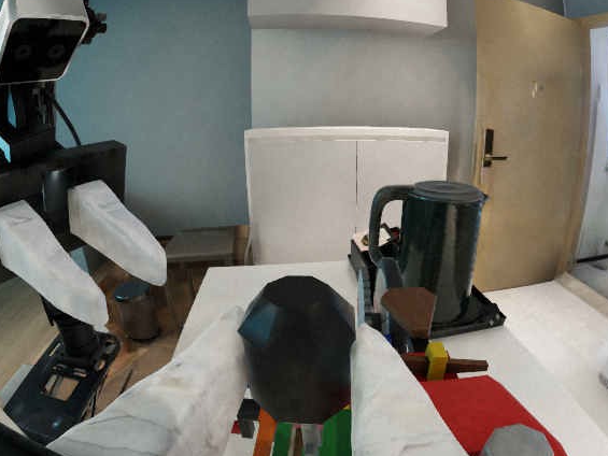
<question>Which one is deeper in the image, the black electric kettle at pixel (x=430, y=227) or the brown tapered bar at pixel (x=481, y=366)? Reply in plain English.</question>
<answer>The black electric kettle is more distant.</answer>
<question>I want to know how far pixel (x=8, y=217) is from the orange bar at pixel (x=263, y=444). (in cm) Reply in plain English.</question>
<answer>roughly 19.9cm</answer>
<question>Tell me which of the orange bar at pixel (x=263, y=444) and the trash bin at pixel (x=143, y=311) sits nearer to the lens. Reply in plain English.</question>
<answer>Pretty sure it's the orange bar.</answer>
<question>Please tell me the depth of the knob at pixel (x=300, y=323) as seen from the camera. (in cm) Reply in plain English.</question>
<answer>Roughly 7.4cm from the viewpoint.</answer>
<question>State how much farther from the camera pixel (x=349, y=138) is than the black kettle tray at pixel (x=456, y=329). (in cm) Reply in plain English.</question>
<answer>Pixel (x=349, y=138) is farther by 119.9cm.</answer>
